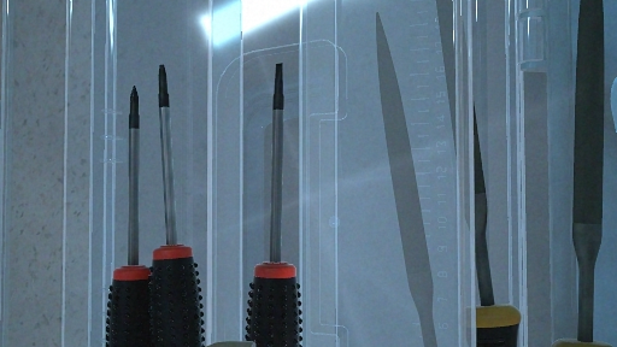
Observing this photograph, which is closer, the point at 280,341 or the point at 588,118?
the point at 280,341

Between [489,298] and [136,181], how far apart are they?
10.4 centimetres

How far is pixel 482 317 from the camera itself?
17.1cm

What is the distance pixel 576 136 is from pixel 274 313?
0.318ft

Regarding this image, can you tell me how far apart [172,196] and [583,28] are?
0.12m

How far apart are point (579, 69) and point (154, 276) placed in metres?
0.13

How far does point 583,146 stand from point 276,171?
0.09 meters

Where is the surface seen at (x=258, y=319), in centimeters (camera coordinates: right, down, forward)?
(-1.2, 3.6, 14.9)

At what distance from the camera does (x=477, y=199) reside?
17.8 cm

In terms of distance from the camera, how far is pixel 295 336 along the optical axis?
15.1 centimetres

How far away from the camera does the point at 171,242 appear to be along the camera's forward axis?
0.536 ft

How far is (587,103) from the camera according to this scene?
0.17m

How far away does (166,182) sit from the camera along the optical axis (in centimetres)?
16.4

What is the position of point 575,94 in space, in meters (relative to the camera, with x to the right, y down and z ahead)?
(0.075, -0.022, 0.173)

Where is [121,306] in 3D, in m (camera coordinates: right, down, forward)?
(-0.049, 0.035, 0.162)

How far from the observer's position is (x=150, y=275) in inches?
6.43

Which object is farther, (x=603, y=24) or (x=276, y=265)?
(x=603, y=24)

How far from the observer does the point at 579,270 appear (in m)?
0.17

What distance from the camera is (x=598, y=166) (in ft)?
0.56
